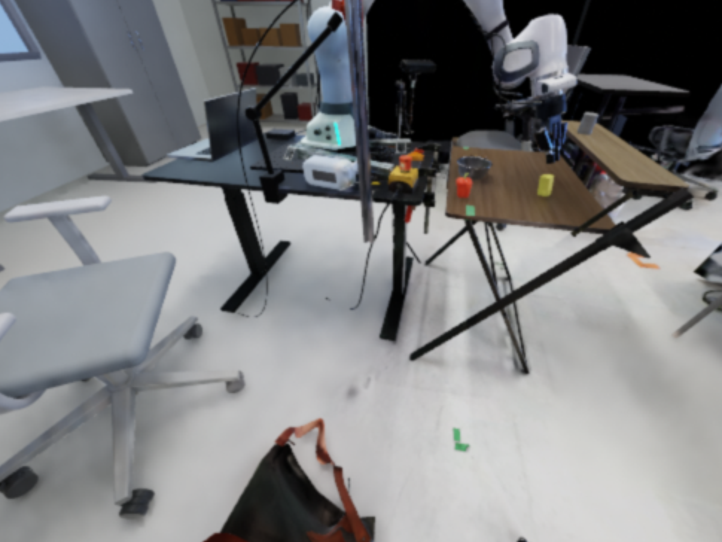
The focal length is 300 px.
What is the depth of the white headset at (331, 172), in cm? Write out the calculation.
True size ≈ 16.7 cm
Endpoints: (303, 169), (355, 176)
Size in the image = sqrt((355 - 303)^2 + (176 - 169)^2) = 52 px
Depth = focal length * true size / size in the image = 300 * 16.7 / 52 = 96.3 cm
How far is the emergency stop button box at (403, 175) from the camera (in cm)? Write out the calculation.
True size ≈ 10.8 cm
Endpoints: (403, 156), (403, 193)
Size in the image = 193 - 156 = 37 px
Depth = focal length * true size / size in the image = 300 * 10.8 / 37 = 87.6 cm
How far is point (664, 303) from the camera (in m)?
1.543
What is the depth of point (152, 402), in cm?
110.4
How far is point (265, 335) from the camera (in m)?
1.352
